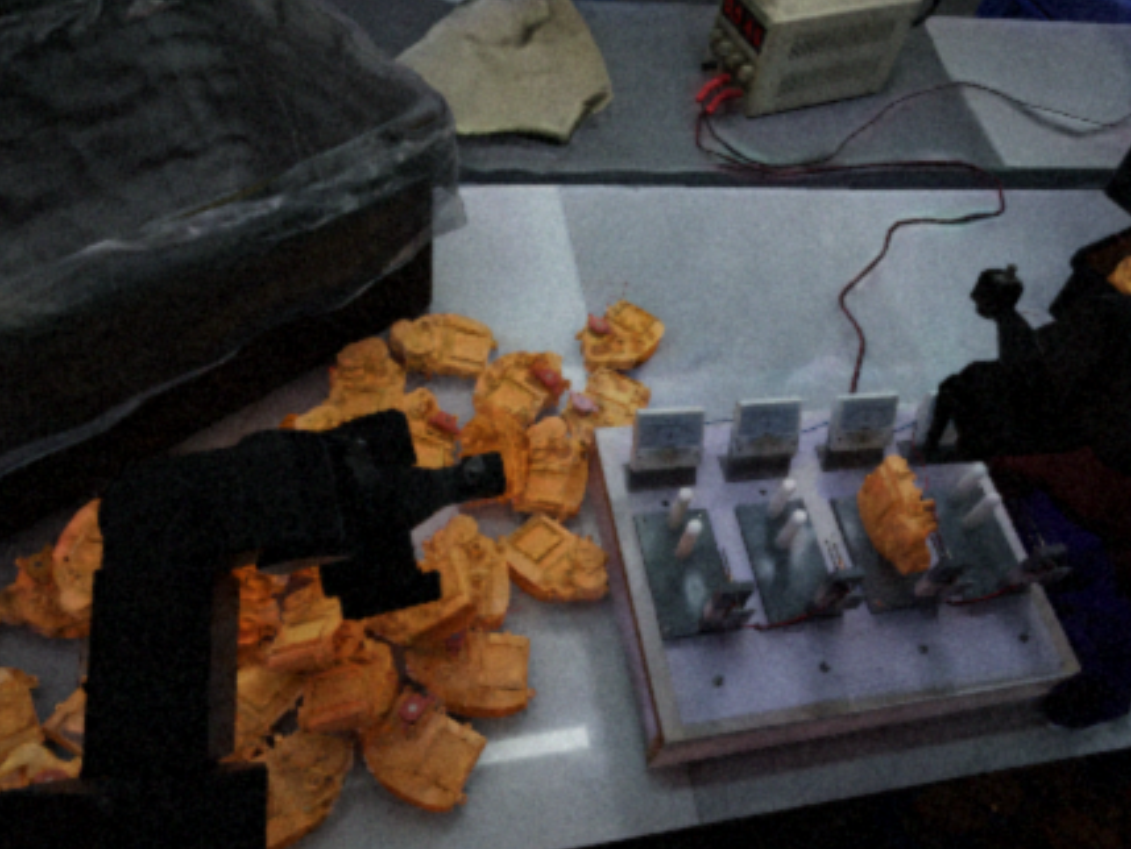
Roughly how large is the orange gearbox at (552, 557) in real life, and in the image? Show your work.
True span ≈ 9.4 cm
Opposite edges: (506, 557), (609, 557)
Span in pixels = 609 - 506 = 103 px
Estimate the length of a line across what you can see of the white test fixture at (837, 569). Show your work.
True span ≈ 31.6 cm
Opposite edges: (808, 411), (867, 727)
Span in pixels = sqrt((867 - 808)^2 + (727 - 411)^2) = 321 px
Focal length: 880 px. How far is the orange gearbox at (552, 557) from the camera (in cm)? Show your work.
Depth = focal length * true span / span in pixels = 880 * 9.4 / 103 = 80.3 cm
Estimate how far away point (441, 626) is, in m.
0.743
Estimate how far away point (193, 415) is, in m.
0.817
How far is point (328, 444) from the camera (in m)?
0.512
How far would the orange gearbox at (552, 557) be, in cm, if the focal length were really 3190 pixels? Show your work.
Depth = focal length * true span / span in pixels = 3190 * 9.4 / 103 = 291.1 cm
